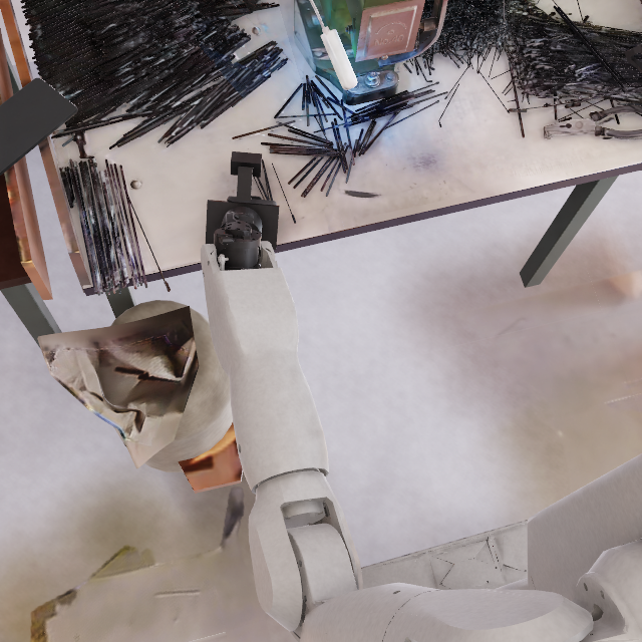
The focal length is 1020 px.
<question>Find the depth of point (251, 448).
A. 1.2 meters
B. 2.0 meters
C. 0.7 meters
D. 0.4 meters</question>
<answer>A.</answer>
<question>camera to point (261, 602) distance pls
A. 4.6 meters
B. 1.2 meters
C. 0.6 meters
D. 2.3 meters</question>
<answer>B.</answer>
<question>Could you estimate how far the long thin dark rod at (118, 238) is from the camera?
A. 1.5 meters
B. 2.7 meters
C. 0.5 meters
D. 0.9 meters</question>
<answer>A.</answer>
